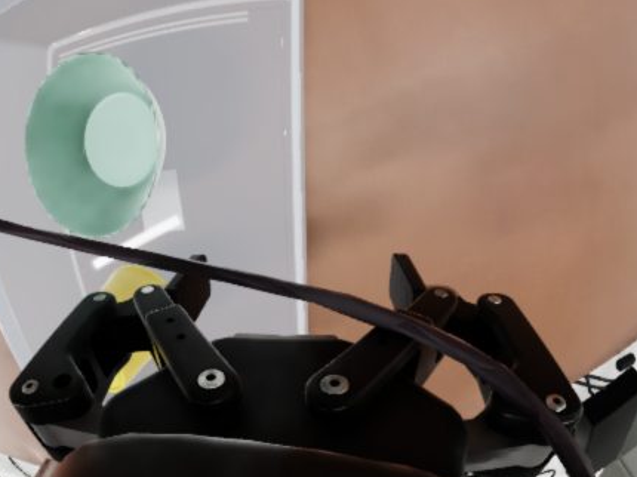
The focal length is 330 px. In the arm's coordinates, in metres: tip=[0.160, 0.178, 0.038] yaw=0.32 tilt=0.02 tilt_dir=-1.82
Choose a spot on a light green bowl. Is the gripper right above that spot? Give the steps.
Light green bowl: at (67, 159)
Going straight down, the gripper lands at: (305, 220)
Gap right in the picture ≈ -0.184 m
Gap up in the picture ≈ 0.056 m
Picture right, in the arm's axes = (cos(yaw), sin(yaw)) = (cos(0.32), sin(0.32)) = (0.949, 0.315)
Picture up, in the arm's axes = (-sin(yaw), cos(yaw)) = (-0.315, 0.949)
Move = gap right * picture right + gap up * picture up = -0.184 * (0.949, 0.315) + 0.056 * (-0.315, 0.949) = (-0.192, -0.005) m
New position = tip + move = (0.160, 0.178) + (-0.192, -0.005) = (-0.032, 0.173) m
Distance to move = sqrt((-0.192)^2 + (-0.005)^2) = 0.192 m
Lined up (within 0.02 m)? 0.192 >= 0.02, so no
